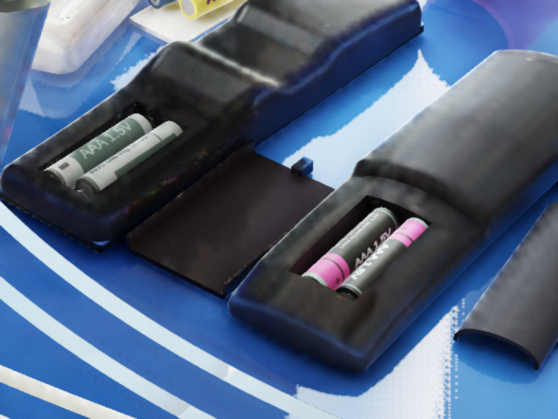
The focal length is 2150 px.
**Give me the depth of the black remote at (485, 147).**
About 0.701 m.

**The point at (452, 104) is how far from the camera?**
About 0.725 m.

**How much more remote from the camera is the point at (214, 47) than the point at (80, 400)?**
About 0.241 m.

